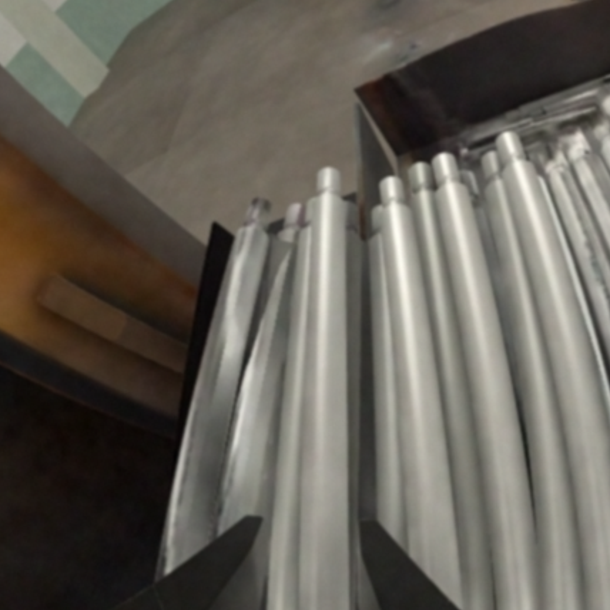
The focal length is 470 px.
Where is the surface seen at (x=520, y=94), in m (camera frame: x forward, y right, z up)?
(0.423, 0.230, 0.217)

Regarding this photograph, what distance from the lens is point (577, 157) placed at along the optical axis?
13.6 centimetres

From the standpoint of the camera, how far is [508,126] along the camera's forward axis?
1.458 feet

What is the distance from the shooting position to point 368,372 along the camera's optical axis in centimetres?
16.0

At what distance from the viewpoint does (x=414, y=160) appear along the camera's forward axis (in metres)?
0.499

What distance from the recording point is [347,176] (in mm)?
1772

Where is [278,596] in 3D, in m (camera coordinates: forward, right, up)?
(0.119, -0.009, -0.085)

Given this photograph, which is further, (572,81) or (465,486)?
(572,81)

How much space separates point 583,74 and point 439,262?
404 mm

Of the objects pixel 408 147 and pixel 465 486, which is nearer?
pixel 465 486

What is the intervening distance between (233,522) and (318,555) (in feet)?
0.090

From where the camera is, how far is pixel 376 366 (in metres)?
0.154

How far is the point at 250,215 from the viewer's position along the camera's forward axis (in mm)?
181

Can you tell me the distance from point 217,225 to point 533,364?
0.135 metres

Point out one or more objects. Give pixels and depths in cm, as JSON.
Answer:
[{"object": "metal rods", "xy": [247, 264], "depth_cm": 16.7}]

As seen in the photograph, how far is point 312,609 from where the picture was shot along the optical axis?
0.106 meters

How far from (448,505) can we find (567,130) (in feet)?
0.435

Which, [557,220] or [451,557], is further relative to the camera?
[557,220]
